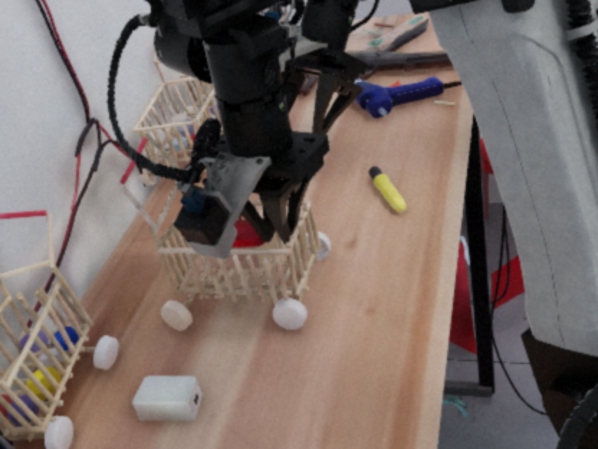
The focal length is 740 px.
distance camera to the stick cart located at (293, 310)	66.6cm
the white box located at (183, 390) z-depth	61.5cm
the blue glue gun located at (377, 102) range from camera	96.9cm
